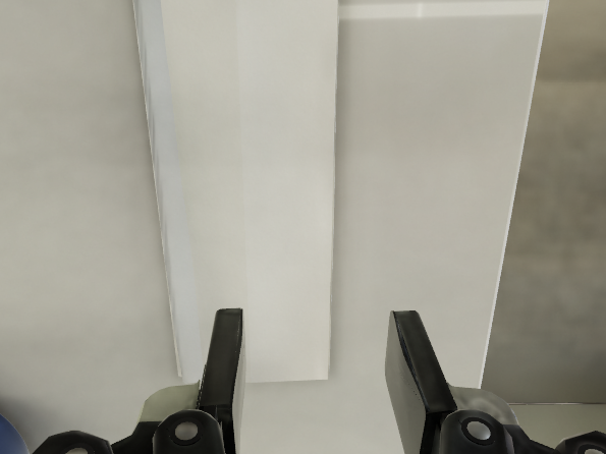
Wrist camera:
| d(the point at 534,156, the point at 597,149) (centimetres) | 4.8 |
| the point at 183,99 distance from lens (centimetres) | 25.1 |
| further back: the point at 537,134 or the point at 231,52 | point at 537,134 |
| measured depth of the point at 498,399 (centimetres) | 11.6 |
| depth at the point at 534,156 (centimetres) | 44.7 |
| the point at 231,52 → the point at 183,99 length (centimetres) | 3.1 |
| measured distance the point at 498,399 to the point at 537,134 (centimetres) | 36.7 |
